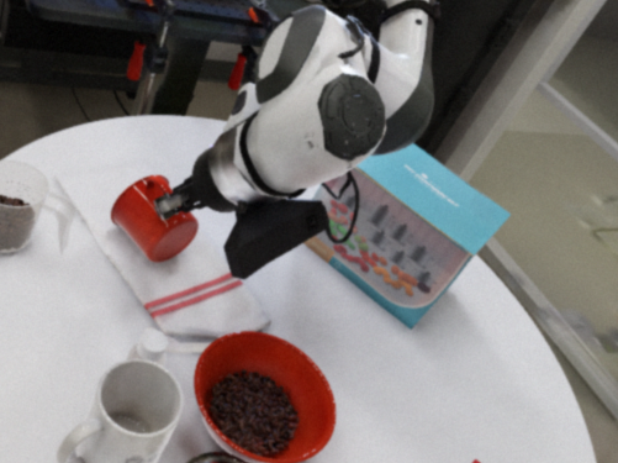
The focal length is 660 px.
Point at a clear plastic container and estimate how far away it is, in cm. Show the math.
Position in the image: (5, 222)
Endpoints: (19, 249), (22, 161)
Apparent span = √((22 − 19)² + (249 − 161)²) = 88 px
Actual span ≈ 10.5 cm
Depth = focal length × actual span ÷ apparent span = 660 × 10.5 ÷ 88 = 78.8 cm
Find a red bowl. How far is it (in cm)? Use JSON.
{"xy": [251, 346], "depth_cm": 77.0}
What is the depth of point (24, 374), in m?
0.685
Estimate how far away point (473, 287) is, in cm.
109.7
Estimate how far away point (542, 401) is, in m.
0.945
